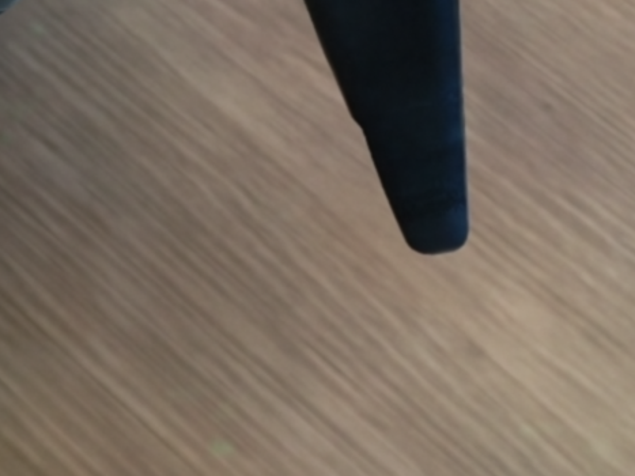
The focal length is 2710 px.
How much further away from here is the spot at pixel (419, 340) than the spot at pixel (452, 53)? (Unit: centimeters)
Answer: Something like 28.5 cm.
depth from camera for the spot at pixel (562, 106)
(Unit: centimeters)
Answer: Somewhere near 67.7 cm.
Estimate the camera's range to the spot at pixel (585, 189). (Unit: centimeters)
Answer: About 65.7 cm.
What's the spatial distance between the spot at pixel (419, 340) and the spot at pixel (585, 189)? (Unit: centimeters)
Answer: Roughly 6.7 cm in a straight line.
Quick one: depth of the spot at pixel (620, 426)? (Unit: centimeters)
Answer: 60.5 cm or so.
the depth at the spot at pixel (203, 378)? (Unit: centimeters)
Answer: I'd say 60.6 cm.
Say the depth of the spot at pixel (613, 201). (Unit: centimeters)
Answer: 65.5 cm or so.
